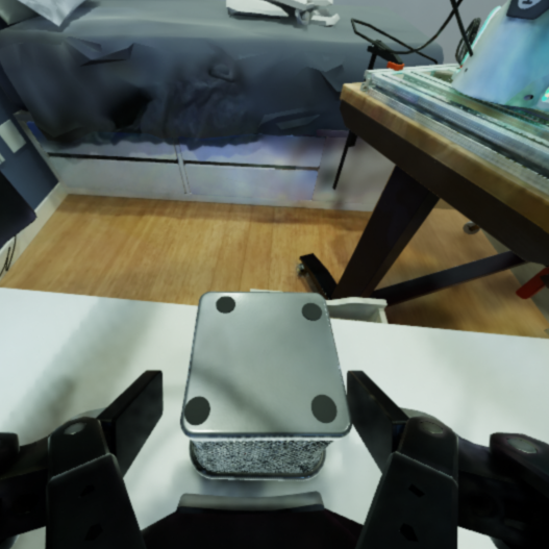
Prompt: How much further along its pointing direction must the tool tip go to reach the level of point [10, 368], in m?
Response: About 0.08 m

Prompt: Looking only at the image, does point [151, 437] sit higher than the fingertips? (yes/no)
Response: No

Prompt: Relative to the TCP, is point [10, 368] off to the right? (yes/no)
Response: No

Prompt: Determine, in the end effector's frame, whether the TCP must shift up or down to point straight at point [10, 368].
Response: Down

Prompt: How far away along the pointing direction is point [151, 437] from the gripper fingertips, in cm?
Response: About 5 cm

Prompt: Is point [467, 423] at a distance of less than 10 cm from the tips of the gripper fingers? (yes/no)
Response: No

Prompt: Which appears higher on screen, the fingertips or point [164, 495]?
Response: The fingertips

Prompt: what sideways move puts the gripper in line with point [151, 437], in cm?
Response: 8 cm left

